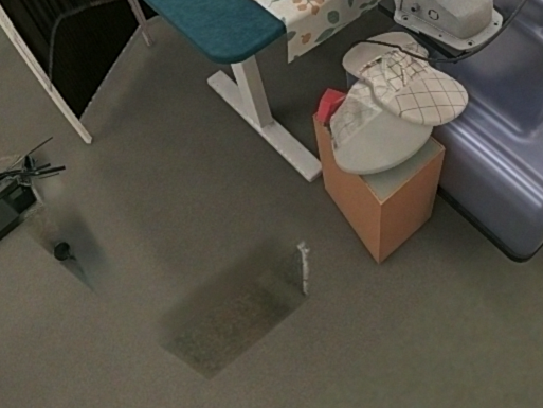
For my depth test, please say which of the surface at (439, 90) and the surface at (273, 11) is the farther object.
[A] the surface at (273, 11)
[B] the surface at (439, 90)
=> B
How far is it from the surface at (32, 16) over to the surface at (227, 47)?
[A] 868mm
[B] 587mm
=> A
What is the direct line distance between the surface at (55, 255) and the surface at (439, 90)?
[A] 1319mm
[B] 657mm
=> A
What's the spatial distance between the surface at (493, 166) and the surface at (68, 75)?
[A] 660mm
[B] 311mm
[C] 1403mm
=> C
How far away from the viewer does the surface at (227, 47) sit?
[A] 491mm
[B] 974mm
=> B
